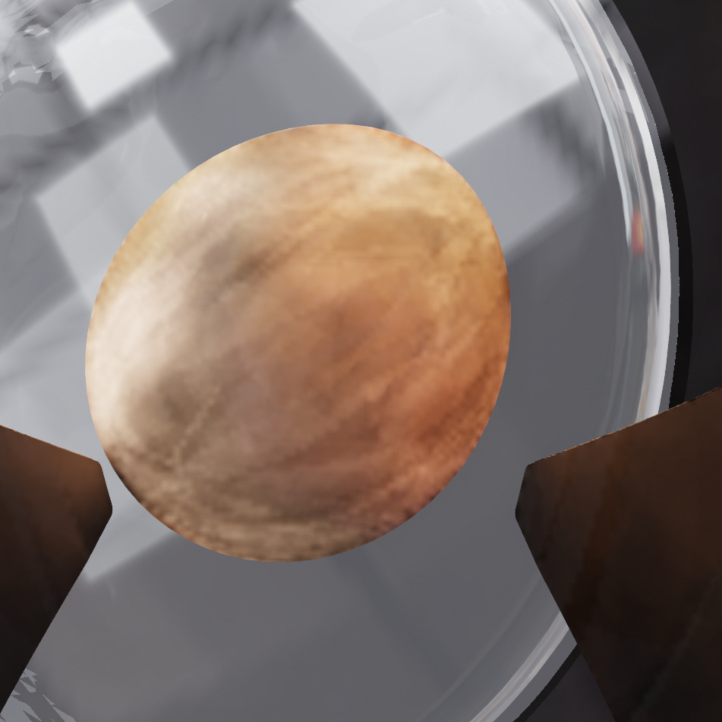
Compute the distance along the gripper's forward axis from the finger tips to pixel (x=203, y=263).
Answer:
1.1 cm.
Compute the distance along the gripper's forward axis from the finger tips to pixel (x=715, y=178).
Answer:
2.5 cm.
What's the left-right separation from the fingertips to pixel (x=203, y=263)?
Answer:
Left: 1.7 cm.
